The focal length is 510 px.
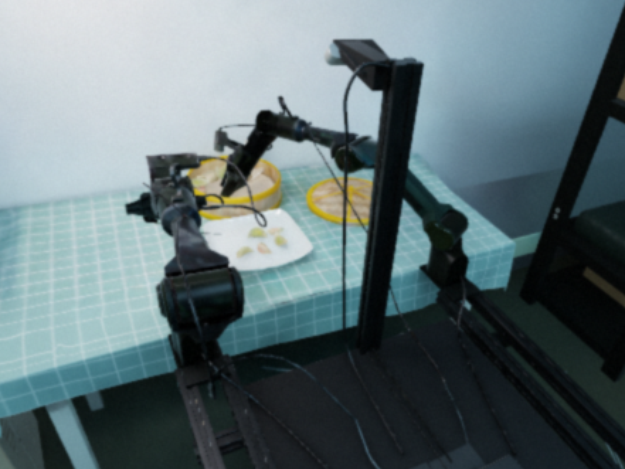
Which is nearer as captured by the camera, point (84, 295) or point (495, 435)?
point (495, 435)

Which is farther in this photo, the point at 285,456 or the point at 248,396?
the point at 248,396

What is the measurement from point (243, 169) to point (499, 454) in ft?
2.981

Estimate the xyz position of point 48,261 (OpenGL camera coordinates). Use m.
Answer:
(-0.597, -0.067, -1.242)

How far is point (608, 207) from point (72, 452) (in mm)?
2022

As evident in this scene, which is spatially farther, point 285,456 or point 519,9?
point 519,9

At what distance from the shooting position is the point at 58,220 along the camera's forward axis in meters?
1.385

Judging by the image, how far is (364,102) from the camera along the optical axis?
1.658 m

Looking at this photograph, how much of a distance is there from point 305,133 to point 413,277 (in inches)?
17.32

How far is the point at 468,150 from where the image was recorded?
6.370ft

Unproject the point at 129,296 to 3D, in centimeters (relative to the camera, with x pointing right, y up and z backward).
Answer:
(-38.9, -13.9, -114.5)

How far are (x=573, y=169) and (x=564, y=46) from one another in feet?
1.490

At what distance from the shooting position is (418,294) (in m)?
1.290

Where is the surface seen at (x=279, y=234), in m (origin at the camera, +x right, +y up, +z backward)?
(-0.079, -0.003, -1.351)

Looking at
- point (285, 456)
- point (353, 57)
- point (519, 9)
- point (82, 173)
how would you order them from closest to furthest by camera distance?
point (353, 57)
point (285, 456)
point (82, 173)
point (519, 9)

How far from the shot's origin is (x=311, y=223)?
141.2cm

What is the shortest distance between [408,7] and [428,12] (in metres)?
0.074

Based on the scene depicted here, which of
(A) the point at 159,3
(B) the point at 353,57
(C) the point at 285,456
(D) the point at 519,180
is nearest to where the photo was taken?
(B) the point at 353,57

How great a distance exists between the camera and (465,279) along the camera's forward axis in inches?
46.72

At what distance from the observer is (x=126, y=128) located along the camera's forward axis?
4.692 ft

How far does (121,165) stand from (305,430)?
943 millimetres

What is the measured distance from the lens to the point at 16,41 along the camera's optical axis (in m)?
1.246

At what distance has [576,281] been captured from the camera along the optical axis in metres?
2.258
